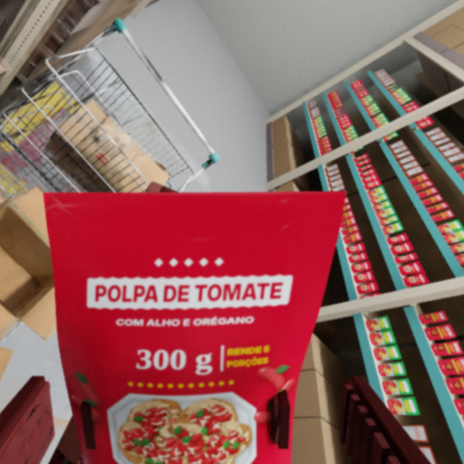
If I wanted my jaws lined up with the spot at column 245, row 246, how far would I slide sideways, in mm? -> 17 mm to the right to line up with the spot at column 245, row 246.
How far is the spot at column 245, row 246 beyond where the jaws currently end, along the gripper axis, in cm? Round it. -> I'd say 2 cm.
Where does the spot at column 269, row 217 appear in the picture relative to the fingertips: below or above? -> The spot at column 269, row 217 appears above the fingertips in the picture.
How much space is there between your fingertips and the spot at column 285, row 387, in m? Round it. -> roughly 0.05 m
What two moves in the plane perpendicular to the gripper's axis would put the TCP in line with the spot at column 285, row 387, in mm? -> The sideways and vertical offset from the gripper's axis to the spot at column 285, row 387 is 36 mm to the right and 16 mm down.
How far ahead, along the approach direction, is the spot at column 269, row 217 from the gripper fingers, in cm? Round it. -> 2 cm.
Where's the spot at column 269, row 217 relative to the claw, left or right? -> That's right.
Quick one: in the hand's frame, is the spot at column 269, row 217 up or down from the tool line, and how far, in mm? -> The gripper's vertical error to the spot at column 269, row 217, expressed in its own frame, is 59 mm up.
